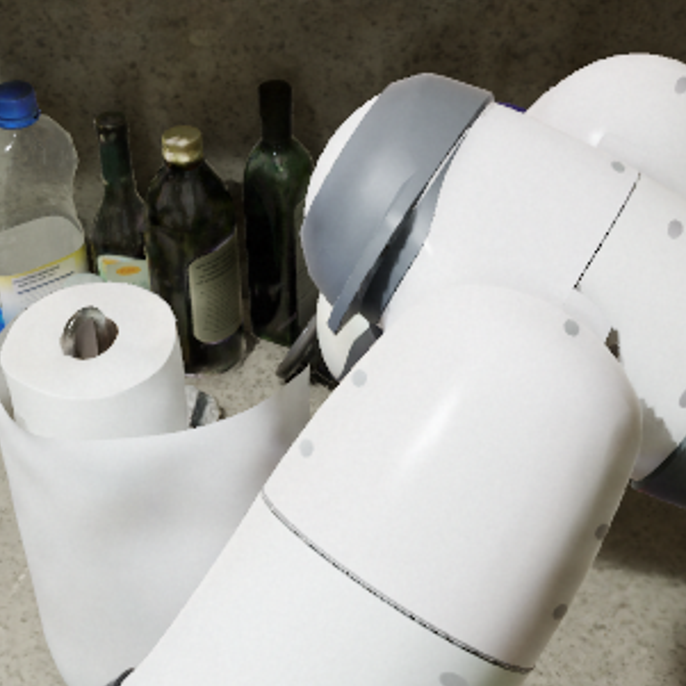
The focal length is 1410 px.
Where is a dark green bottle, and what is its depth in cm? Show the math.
Pixel: (208, 295)
Edges: (148, 273), (239, 264)
Apparent size = √((239 − 148)² + (273 − 264)²) = 91 px
Physical size ≈ 8.4 cm
Distance from the camera = focal length × physical size ÷ apparent size = 1410 × 8.4 ÷ 91 = 130.2 cm
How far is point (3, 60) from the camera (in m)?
1.312
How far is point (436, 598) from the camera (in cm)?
43.9
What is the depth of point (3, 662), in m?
1.112
